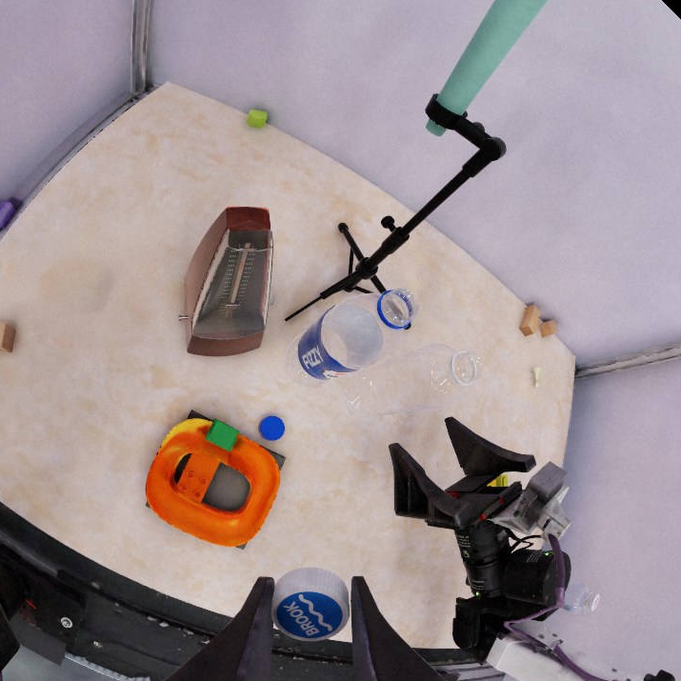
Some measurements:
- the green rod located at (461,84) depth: 204 millimetres
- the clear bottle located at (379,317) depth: 254 millimetres
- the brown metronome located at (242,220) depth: 235 millimetres
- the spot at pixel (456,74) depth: 201 millimetres
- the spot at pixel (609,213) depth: 417 millimetres
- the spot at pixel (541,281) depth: 616 millimetres
